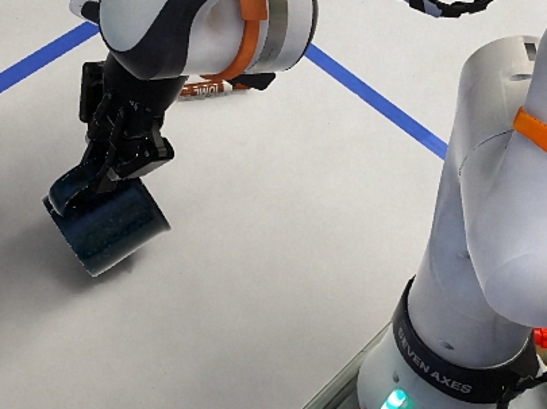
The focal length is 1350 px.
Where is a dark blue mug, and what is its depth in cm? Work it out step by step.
Position in the image: (128, 220)
Edge pixels: (64, 237), (144, 184)
Apparent span = √((144 − 64)² + (237 − 184)²) = 96 px
Physical span ≈ 9.2 cm
Depth = focal length × physical span ÷ apparent span = 1350 × 9.2 ÷ 96 = 129.4 cm
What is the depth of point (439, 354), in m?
1.150
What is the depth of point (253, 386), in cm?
132.5
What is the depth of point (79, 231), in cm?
131.1
